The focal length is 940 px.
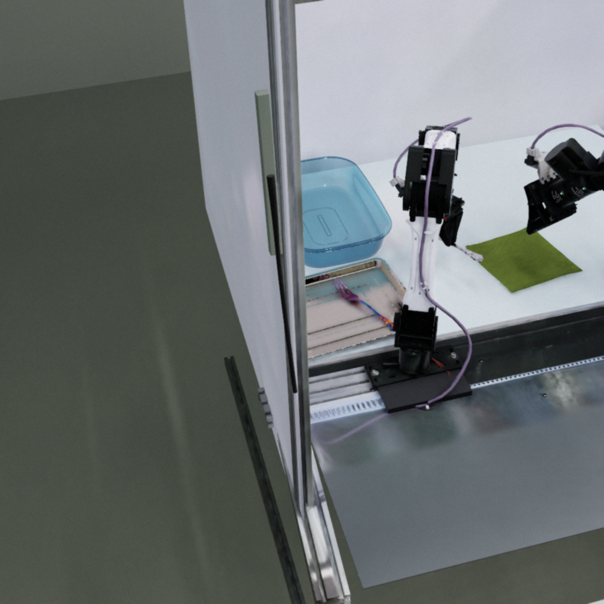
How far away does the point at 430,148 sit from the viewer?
181.8cm

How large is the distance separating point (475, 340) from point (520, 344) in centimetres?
10.1

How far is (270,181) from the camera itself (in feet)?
3.588

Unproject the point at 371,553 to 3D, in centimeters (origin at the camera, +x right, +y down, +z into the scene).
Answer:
(12.3, 44.1, 164.8)

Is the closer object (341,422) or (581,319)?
(341,422)

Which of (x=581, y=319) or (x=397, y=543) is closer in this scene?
(x=397, y=543)

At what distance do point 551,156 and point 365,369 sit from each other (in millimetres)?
588

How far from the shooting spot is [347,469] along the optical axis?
70.50 inches

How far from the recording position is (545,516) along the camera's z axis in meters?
1.695

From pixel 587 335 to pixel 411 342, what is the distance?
418 mm

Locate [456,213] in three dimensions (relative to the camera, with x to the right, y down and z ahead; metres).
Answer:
(0.346, -0.199, 2.107)

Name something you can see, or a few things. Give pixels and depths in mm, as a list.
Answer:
- green napkin (532,257): 2255 mm

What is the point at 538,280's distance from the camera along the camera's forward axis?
7.176 ft

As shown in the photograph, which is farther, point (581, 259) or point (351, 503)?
point (581, 259)

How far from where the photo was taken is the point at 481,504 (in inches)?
67.73

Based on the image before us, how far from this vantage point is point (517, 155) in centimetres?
260.2

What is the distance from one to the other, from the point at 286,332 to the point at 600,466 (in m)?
0.865

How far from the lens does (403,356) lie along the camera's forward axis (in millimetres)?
1928
